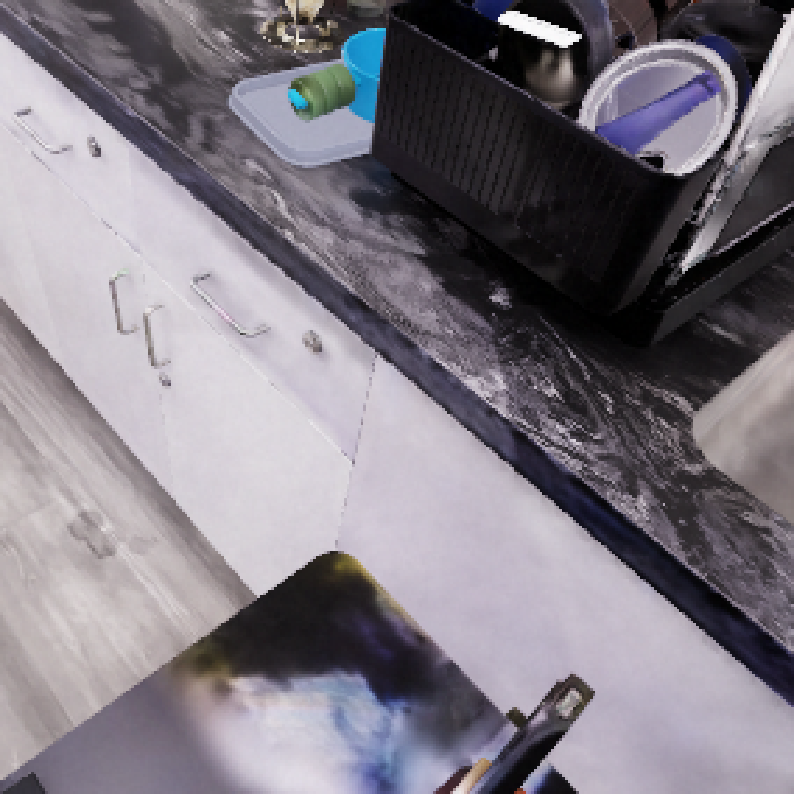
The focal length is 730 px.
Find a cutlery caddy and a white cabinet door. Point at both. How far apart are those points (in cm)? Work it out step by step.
Cutlery caddy: at (445, 113), depth ~ 53.9 cm
White cabinet door: at (118, 376), depth ~ 124.4 cm
Offset across the image ~ 43.2 cm
Depth offset = 124.4 - 53.9 = 70.5 cm
Distance = sqrt(offset across the image**2 + depth offset**2) = sqrt(43.2**2 + 70.5**2) = 82.7 cm
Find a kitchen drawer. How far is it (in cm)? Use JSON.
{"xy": [96, 166], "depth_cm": 88.4}
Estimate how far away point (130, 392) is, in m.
1.243
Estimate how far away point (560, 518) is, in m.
0.544
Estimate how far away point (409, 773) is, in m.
0.420
